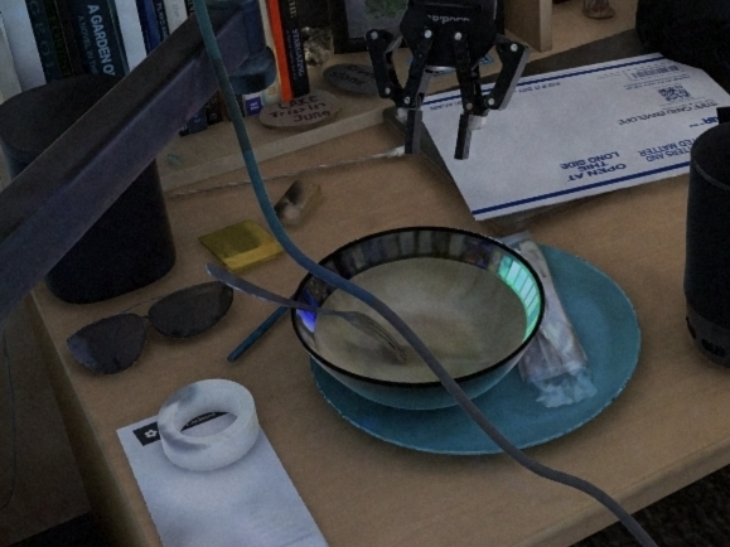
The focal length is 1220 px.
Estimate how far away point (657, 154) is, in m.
1.20
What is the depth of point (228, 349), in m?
1.02
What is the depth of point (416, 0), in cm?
99.0
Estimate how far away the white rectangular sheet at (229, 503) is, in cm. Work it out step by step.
Actual span: about 9.8 cm
Edge pixels: (159, 534), (289, 478)
Span in pixels = sqrt((289 - 159)^2 + (534 - 478)^2) = 142 px
Depth = focal length * actual span / span in pixels = 1220 * 9.8 / 142 = 84.2 cm
